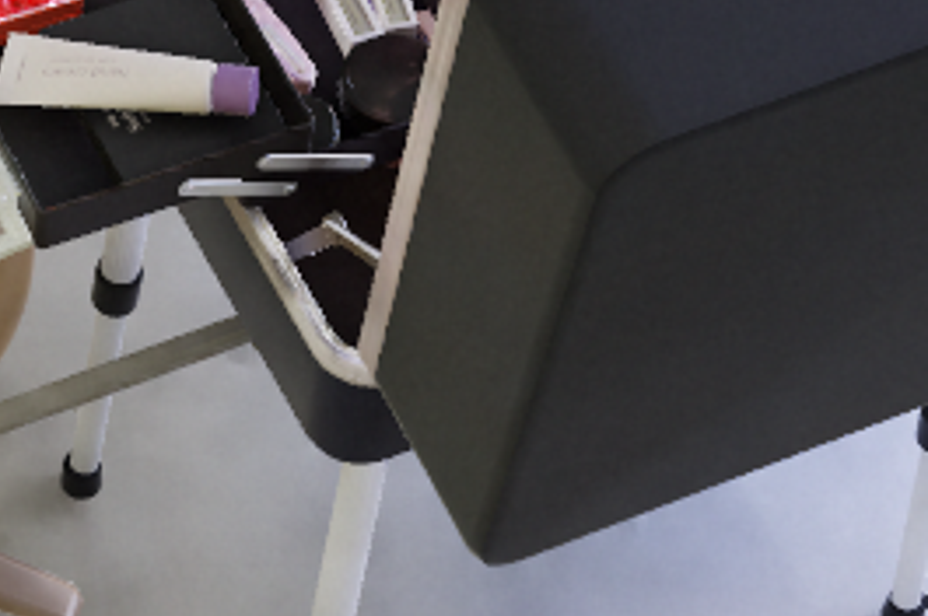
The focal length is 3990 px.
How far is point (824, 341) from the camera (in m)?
1.915
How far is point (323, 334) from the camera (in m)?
2.068
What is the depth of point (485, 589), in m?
2.702
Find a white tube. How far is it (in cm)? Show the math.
Position in the image: (68, 71)
Endpoints: (0, 67), (209, 94)
Span in the image = √((209 − 0)² + (94 − 67)²) = 211 px
Physical span ≈ 11.4 cm
Depth = focal length × physical span / span in the image = 3990 × 11.4 / 211 = 215.6 cm
